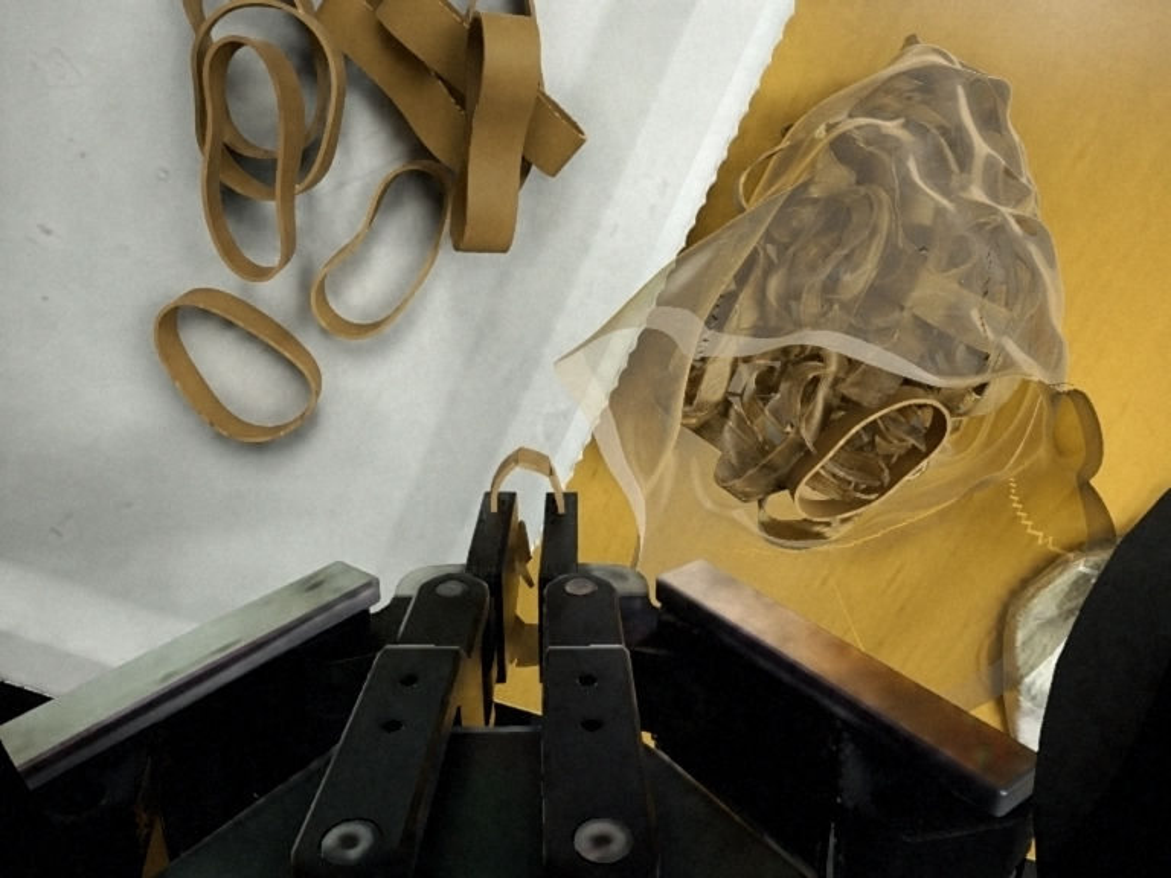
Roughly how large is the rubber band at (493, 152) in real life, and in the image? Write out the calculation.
True span ≈ 5.3 cm
Opposite edges: (484, 252), (507, 14)
Apparent span = √((507 − 484)² + (252 − 14)²) = 239 px
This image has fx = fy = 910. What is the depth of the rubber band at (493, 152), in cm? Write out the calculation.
Distance from the camera = focal length × true span / apparent span = 910 × 5.3 / 239 = 20.2 cm
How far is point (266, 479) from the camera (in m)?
0.279
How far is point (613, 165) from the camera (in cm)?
24.0
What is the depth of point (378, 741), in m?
0.106
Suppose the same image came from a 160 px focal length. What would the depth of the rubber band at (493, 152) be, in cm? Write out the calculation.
Distance from the camera = focal length × true span / apparent span = 160 × 5.3 / 239 = 3.5 cm
